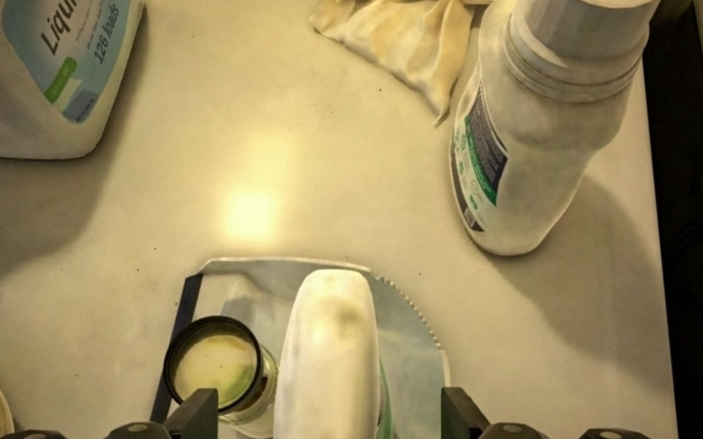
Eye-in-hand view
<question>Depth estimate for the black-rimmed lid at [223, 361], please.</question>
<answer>Approximately 29.7 centimeters.</answer>
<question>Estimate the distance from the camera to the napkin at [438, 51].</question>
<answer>Approximately 49.8 centimeters.</answer>
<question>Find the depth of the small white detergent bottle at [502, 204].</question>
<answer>Approximately 37.8 centimeters.</answer>
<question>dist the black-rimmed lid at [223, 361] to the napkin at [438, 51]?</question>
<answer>Approximately 33.4 centimeters.</answer>
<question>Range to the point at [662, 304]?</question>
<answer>Approximately 42.1 centimeters.</answer>
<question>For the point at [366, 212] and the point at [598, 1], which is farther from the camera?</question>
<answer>The point at [366, 212].</answer>
